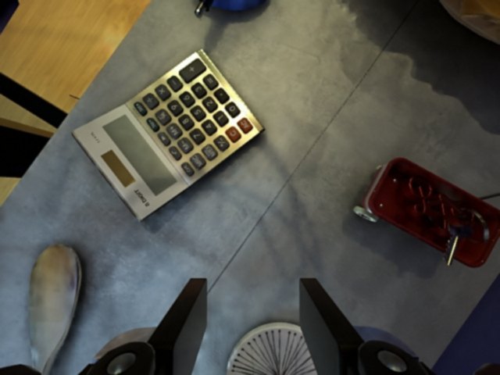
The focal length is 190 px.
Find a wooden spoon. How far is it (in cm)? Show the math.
Location: (52, 290)
Edge pixels: (28, 305), (74, 312)
Span in pixels = √((74 - 28)² + (312 - 305)²) = 47 px
Real span ≈ 4.7 cm
Depth = focal length · real span / span in pixels = 190 · 4.7 / 47 = 19.0 cm
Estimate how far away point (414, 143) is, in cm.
18.8
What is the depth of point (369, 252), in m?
0.186
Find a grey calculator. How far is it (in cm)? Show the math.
Location: (185, 149)
Edge pixels: (105, 178), (230, 85)
Span in pixels = √((230 - 105)² + (178 - 85)²) = 156 px
Real span ≈ 14.1 cm
Depth = focal length · real span / span in pixels = 190 · 14.1 / 156 = 17.2 cm
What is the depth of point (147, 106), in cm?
17.6
